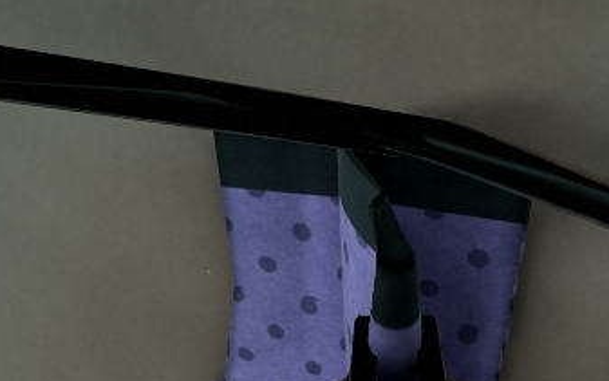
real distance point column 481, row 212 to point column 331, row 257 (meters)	0.064
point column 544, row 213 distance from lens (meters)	0.173
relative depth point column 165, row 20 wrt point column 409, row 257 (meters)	0.085
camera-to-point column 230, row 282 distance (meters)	0.252
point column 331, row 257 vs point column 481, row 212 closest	point column 481, row 212
